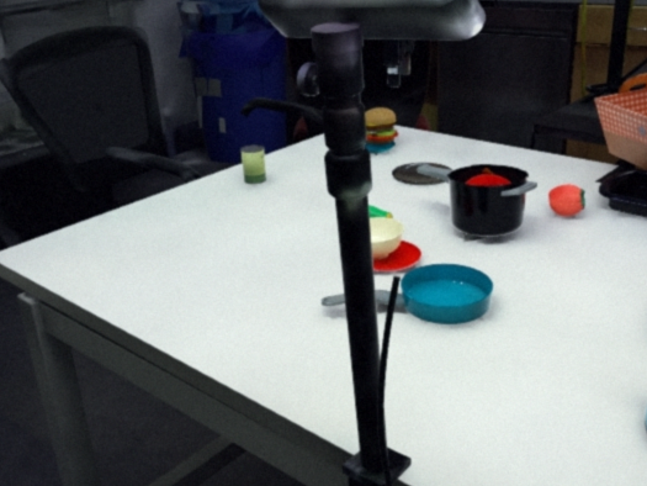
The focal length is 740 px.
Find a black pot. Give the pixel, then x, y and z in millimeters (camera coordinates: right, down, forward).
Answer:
[486,209], at (232, -48, 1043)

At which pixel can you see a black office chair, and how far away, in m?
(97, 120), 2.325 m

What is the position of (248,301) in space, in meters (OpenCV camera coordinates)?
(-0.096, 0.075, 0.946)

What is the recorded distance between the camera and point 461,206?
106.4 centimetres

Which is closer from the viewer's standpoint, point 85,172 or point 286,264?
point 286,264

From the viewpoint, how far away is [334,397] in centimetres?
75.3

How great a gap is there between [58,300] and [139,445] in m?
0.989

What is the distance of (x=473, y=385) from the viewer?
761 mm

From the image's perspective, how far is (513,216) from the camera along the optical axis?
1.054 m

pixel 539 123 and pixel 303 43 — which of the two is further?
pixel 303 43

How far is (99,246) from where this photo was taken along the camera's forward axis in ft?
3.695

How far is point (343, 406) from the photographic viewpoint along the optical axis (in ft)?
2.428

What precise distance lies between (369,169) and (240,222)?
68.6 centimetres

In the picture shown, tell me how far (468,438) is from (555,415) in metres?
0.093

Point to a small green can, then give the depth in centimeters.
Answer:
(255, 162), 132.8 centimeters

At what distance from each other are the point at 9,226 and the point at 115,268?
200.7 cm

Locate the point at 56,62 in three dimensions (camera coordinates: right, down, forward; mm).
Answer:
(-798, -539, 2192)

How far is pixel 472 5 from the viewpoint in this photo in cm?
44.2

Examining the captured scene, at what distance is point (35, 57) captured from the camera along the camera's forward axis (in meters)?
2.128

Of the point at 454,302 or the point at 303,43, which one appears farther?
the point at 303,43
